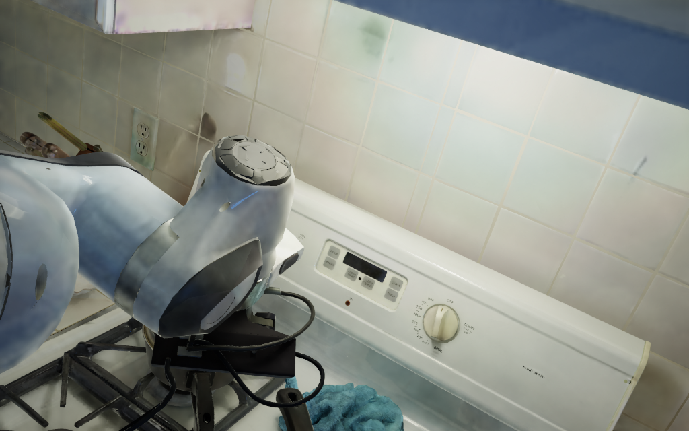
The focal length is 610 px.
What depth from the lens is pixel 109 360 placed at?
37.47 inches

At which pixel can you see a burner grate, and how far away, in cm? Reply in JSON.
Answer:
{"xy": [54, 367], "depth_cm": 87.3}

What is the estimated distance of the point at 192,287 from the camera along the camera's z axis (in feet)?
1.512

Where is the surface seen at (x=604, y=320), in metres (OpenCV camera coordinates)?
(0.371, 0.149, 0.873)

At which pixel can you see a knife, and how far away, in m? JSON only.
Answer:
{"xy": [81, 145], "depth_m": 1.000}

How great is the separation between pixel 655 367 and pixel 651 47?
0.651 metres

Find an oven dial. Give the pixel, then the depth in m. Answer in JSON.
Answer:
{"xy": [436, 322], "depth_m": 0.855}

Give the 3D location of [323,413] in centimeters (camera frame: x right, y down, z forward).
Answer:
(-2.9, 27.0, 83.6)

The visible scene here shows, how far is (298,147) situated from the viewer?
41.61 inches

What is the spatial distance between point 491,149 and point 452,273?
0.188 meters

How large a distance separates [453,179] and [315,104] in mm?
266

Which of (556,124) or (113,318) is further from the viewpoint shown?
(113,318)

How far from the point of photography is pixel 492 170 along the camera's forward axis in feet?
2.935

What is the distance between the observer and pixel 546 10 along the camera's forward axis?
36.7 cm

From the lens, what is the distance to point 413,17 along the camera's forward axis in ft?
1.343

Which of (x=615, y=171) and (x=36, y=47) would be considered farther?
(x=36, y=47)

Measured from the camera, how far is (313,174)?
1056mm

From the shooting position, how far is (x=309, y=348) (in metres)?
1.038

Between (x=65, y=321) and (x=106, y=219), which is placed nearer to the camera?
(x=106, y=219)

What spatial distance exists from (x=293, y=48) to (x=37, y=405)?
2.153 ft
